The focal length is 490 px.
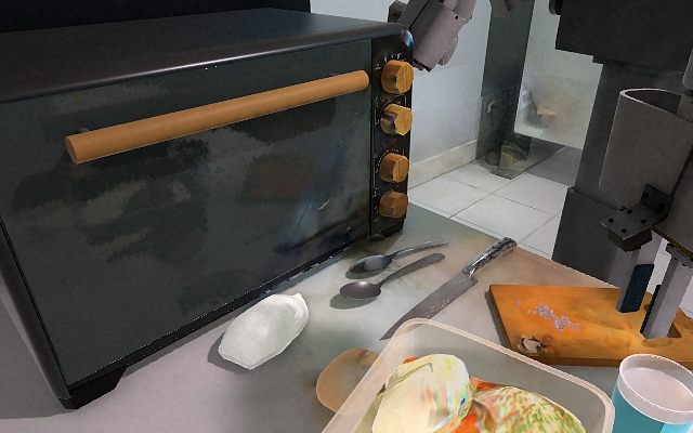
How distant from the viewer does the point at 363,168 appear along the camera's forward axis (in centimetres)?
69.6

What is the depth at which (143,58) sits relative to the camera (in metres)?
0.450

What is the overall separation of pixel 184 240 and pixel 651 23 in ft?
2.700

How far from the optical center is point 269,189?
1.922ft

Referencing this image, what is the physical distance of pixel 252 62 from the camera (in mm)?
510

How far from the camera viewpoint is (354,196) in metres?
0.704

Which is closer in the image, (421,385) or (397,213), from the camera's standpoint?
(421,385)

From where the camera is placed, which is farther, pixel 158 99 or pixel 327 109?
pixel 327 109

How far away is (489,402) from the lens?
432mm

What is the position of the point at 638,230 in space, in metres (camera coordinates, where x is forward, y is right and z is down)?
(0.372, 0.223, 0.010)

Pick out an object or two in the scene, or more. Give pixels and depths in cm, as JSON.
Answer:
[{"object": "translucent food container", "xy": [465, 348], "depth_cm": 48.5}, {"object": "food scrap", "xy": [526, 344], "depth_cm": 55.9}, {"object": "white packet", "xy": [255, 348], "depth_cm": 54.6}, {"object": "black electric oven", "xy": [129, 223], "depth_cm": 47.5}, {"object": "grey spoon", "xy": [373, 264], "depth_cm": 73.6}, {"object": "metal spoon", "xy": [369, 292], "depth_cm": 67.5}]

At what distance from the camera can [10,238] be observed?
406mm

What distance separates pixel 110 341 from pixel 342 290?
0.285 meters

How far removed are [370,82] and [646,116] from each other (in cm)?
35.0

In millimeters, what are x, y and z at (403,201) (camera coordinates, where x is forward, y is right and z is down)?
(748, 87, -23)

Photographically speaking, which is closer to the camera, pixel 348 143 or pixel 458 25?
pixel 348 143

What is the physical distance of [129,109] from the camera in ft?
1.437

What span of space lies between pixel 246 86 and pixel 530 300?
1.461ft
